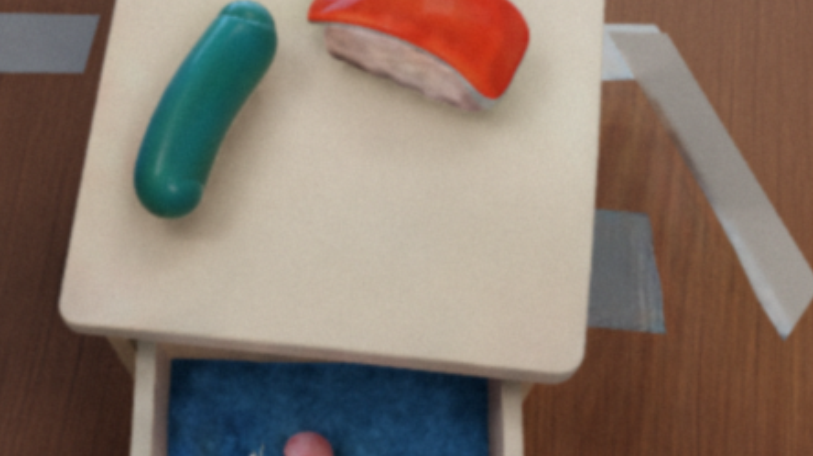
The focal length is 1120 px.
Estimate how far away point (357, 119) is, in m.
0.34
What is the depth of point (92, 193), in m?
0.33
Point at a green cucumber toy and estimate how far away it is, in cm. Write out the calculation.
Location: (209, 114)
Opposite edges: (148, 212), (256, 1)
Size in the image = √((256 − 148)² + (212 − 1)²) = 237 px
Physical size ≈ 7.0 cm
Distance from the camera = focal length × physical size / size in the image = 1120 × 7.0 / 237 = 33.1 cm
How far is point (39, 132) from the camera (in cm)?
44.9
